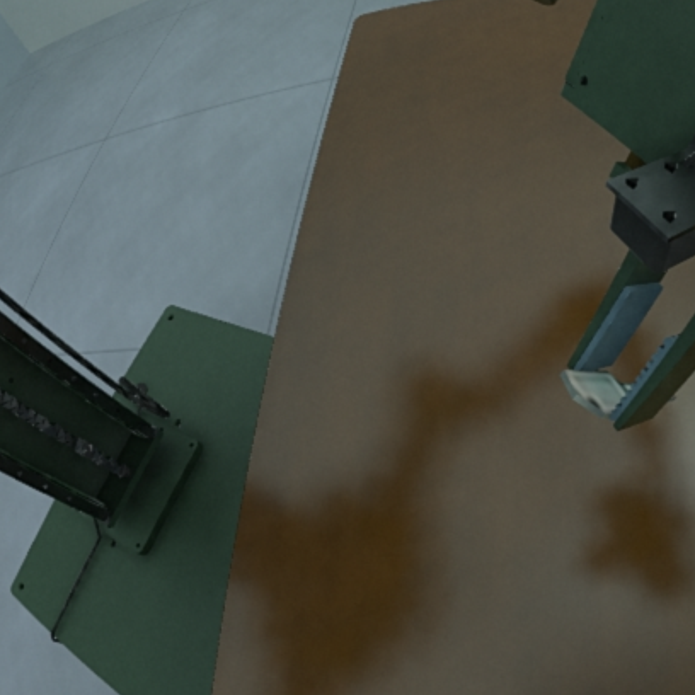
Comparing how far the surface at 593,205 and the small white block located at 603,396 are from the camera, the farther is the surface at 593,205.
The distance between the camera and the surface at 682,612 comes out to 342 mm.
The z-distance from the camera to the surface at 132,578 is 722 mm.
Seen from the camera, the surface at 530,273 lies at a depth of 516 mm.
Between the surface at 516,63 and the surface at 353,55, the lens is nearest to the surface at 516,63.
The distance from the small white block located at 603,396 to the surface at 516,63 is 572 mm.
The camera is separated from the surface at 615,50 by 183 mm.
